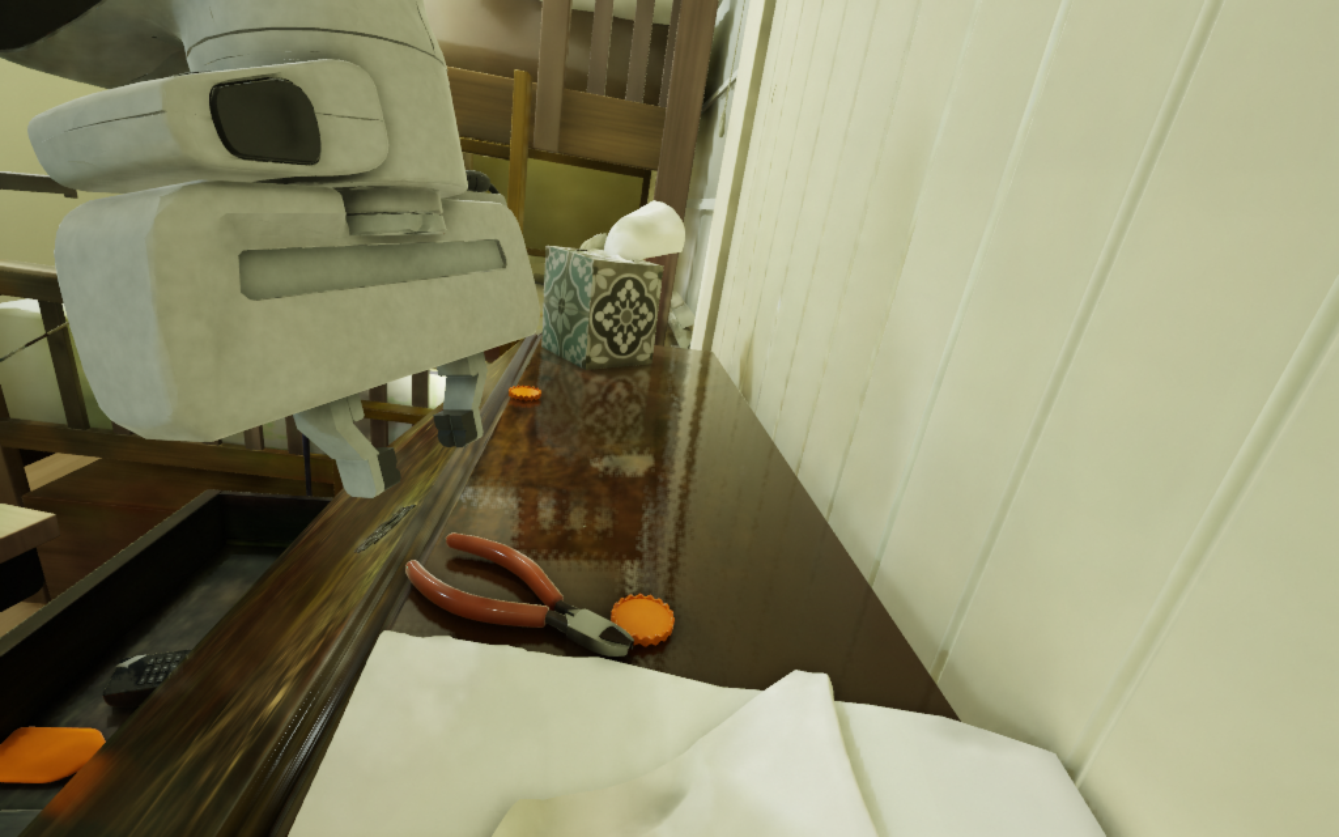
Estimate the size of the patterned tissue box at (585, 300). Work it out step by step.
Real span ≈ 14.8 cm
Opposite edges: (544, 299), (658, 304)
Apparent span = √((658 − 544)² + (304 − 299)²) = 114 px
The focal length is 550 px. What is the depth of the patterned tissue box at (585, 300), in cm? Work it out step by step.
Depth = focal length × real span / apparent span = 550 × 14.8 / 114 = 71.4 cm
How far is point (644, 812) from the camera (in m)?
0.19
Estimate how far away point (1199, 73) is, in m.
0.21
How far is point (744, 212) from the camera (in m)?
0.86
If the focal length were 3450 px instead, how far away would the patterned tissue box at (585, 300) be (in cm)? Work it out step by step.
Depth = focal length × real span / apparent span = 3450 × 14.8 / 114 = 447.9 cm
